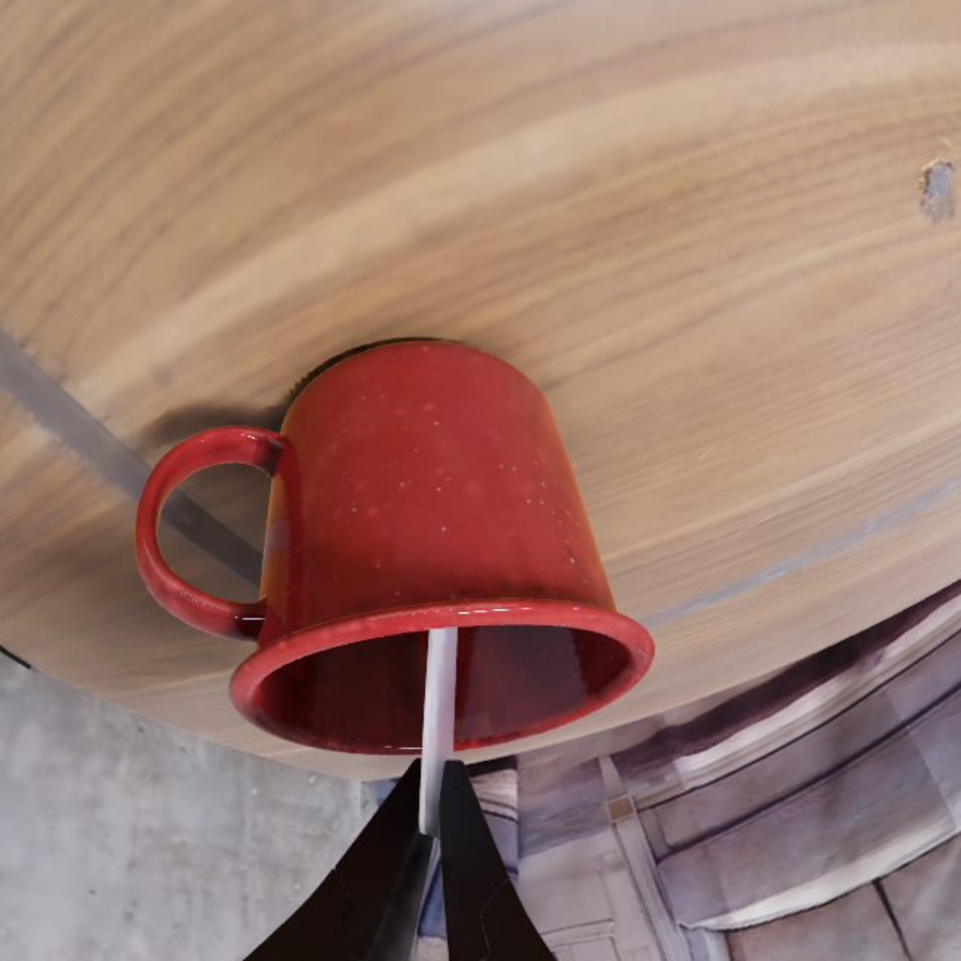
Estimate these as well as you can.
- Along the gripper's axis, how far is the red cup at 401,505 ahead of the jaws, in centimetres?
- 1.7 cm
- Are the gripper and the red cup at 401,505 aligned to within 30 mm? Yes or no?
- No
